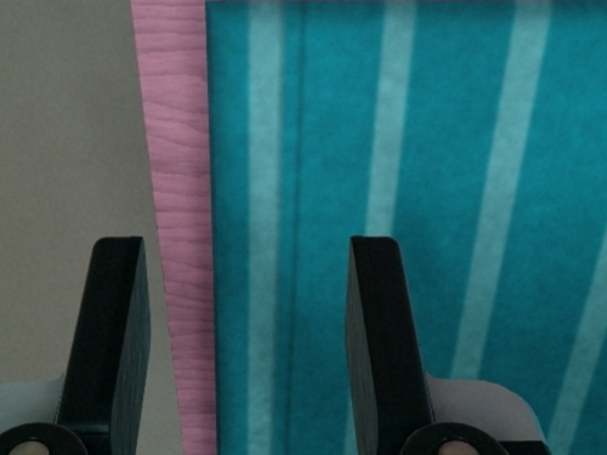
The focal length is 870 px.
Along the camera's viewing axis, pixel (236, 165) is 18.3 cm out.
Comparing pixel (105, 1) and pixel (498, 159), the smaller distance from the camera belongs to pixel (498, 159).
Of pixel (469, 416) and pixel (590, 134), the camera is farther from pixel (590, 134).
